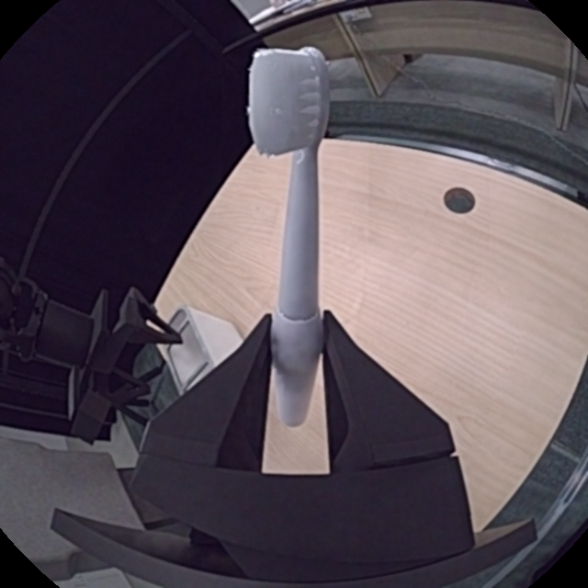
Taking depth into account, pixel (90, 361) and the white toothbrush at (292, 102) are 0.257m apart.
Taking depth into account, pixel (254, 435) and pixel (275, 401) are 0.289m apart.
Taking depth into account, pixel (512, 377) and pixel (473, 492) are 0.144m apart.
